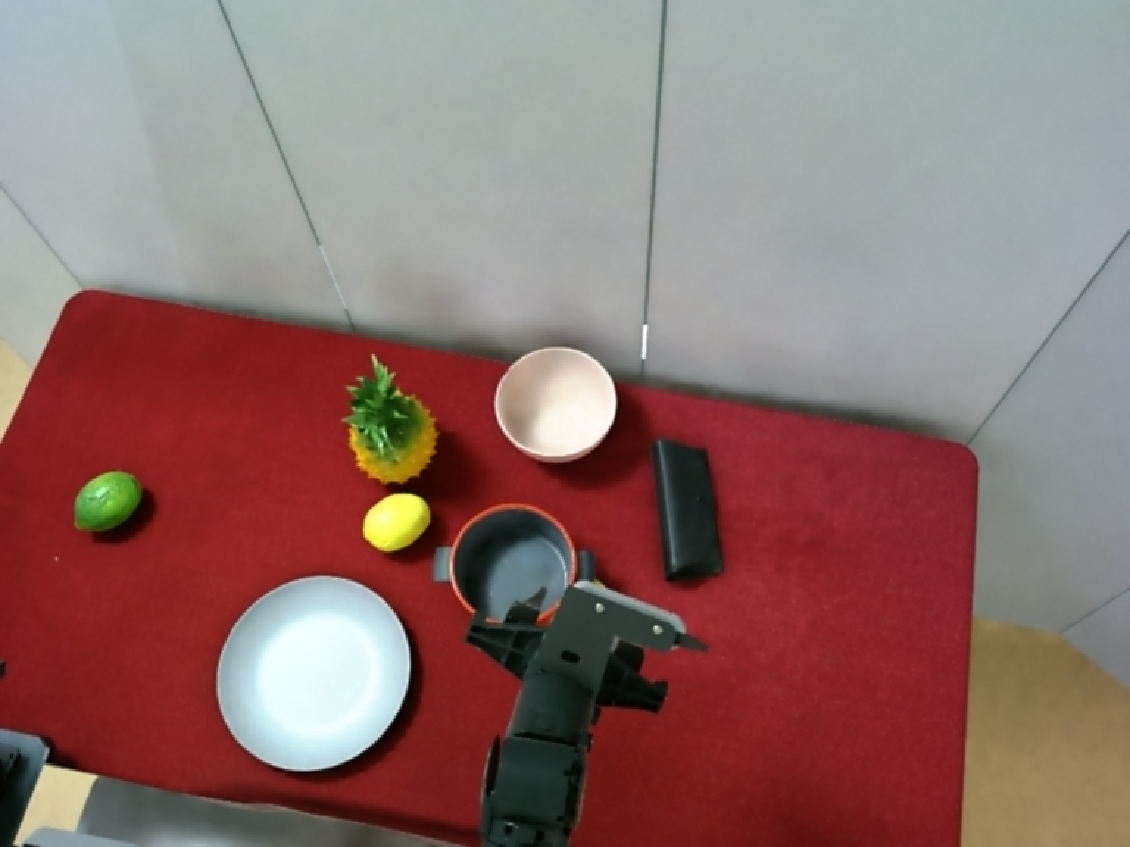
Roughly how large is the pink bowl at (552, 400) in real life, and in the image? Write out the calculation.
Physical size ≈ 14.6 cm
Endpoints: (503, 431), (609, 378)
Size in pixels = √((609 - 503)² + (431 - 378)²) = 119 px
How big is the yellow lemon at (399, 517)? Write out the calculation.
Physical size ≈ 7.7 cm
Endpoints: (373, 544), (420, 497)
Size in pixels = √((420 - 373)² + (544 - 497)²) = 66 px
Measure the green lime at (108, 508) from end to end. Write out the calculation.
Physical size ≈ 6.7 cm
Endpoints: (108, 473), (108, 529)
Size in pixels = 529 - 473 = 56 px
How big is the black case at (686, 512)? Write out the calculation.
Physical size ≈ 16.8 cm
Endpoints: (679, 442), (694, 579)
Size in pixels = √((694 - 679)² + (579 - 442)²) = 138 px
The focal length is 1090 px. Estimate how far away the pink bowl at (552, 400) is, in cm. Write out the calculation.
Distance from the camera = focal length · physical size / size in pixels = 1090 · 14.6 / 119 = 133.7 cm
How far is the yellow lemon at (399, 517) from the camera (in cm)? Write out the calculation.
Distance from the camera = focal length · physical size / size in pixels = 1090 · 7.7 / 66 = 127.2 cm
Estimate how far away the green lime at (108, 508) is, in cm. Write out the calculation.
Distance from the camera = focal length · physical size / size in pixels = 1090 · 6.7 / 56 = 130.4 cm
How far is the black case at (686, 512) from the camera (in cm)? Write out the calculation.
Distance from the camera = focal length · physical size / size in pixels = 1090 · 16.8 / 138 = 132.7 cm
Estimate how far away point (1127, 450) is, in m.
1.347
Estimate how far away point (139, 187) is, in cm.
126.6
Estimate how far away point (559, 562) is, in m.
1.306
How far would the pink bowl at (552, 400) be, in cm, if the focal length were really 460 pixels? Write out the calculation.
Distance from the camera = focal length · physical size / size in pixels = 460 · 14.6 / 119 = 56.4 cm
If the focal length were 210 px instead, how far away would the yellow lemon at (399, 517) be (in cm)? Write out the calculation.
Distance from the camera = focal length · physical size / size in pixels = 210 · 7.7 / 66 = 24.5 cm
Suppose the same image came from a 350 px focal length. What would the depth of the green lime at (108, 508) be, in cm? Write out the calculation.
Distance from the camera = focal length · physical size / size in pixels = 350 · 6.7 / 56 = 41.9 cm
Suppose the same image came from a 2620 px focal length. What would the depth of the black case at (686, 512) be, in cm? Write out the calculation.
Distance from the camera = focal length · physical size / size in pixels = 2620 · 16.8 / 138 = 319.0 cm
